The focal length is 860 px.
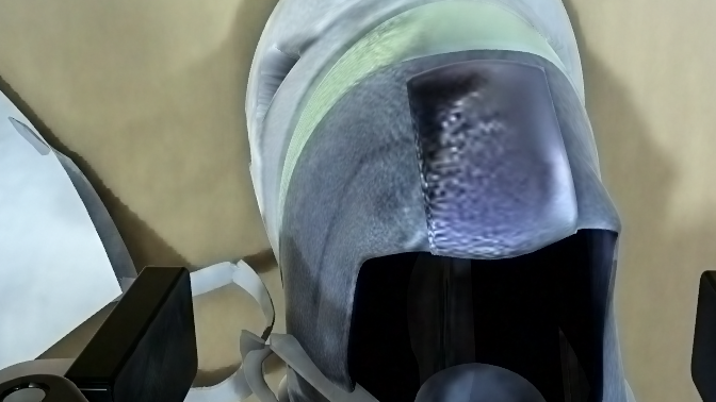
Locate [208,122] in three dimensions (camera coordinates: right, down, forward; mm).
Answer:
(-40, -21, 236)

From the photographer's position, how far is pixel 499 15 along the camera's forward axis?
0.567 ft

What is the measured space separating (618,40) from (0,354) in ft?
0.61

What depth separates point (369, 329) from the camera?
22.6 cm

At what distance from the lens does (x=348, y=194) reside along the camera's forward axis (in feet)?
0.51

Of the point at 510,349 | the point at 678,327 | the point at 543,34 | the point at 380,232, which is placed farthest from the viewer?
the point at 678,327

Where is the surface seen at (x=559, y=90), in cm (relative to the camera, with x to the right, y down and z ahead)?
(3.8, -2.1, 15.8)

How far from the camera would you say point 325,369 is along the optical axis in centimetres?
16.9

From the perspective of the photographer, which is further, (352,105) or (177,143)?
(177,143)

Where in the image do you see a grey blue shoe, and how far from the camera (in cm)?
(427, 121), 13.6 cm

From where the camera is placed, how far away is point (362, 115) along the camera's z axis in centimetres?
15.9

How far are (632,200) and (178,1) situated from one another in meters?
0.14

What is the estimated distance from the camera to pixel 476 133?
0.13m

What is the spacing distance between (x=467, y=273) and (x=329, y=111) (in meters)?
0.07

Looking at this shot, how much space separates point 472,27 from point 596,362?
71mm

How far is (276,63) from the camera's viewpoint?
213 millimetres

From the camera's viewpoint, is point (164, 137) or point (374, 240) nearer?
point (374, 240)

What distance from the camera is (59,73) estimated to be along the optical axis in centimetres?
23.0
